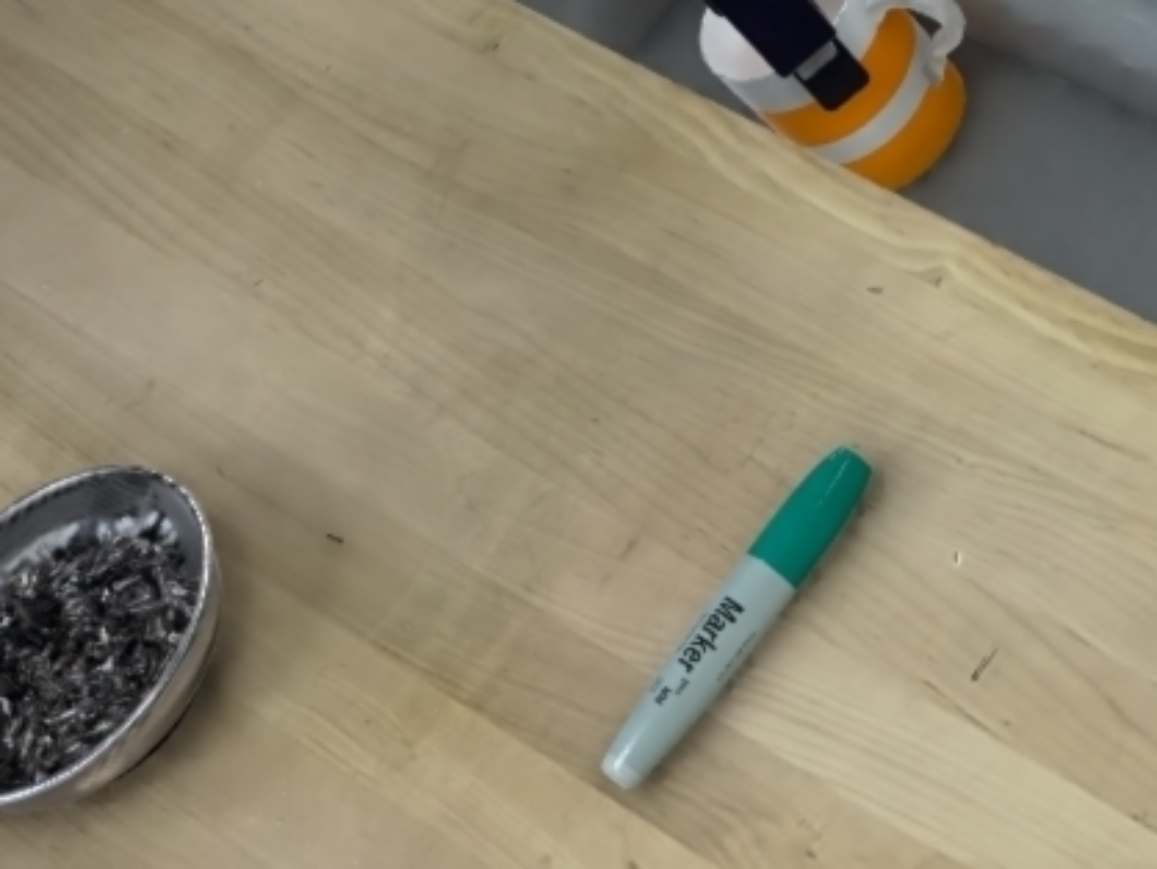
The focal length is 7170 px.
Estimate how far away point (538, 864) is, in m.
2.414
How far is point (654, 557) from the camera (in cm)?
247.1
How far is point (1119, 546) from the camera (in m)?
2.351
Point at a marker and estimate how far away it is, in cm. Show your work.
Pixel: (640, 737)
Edges: (614, 780), (772, 570)
Size in the image = √((772 − 614)² + (780 − 570)²) = 263 px
Actual size ≈ 8.9 cm
Distance = focal length × actual size ÷ size in the image = 7170 × 8.9 ÷ 263 = 242.6 cm
